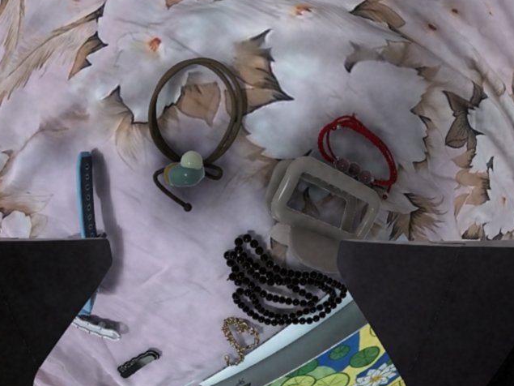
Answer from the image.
- gripper-frame in-plane gripper move to the white hair clip located at <107, 334>: 113 millimeters left and 124 millimeters down
- the red cord bracelet located at <344, 165> left-right relation to gripper: right
- jaw tips to the red cord bracelet located at <344, 165> forward along the gripper's pointing direction: 65 millimeters
- gripper lateral delta to the black bead necklace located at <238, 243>: 6 millimeters right
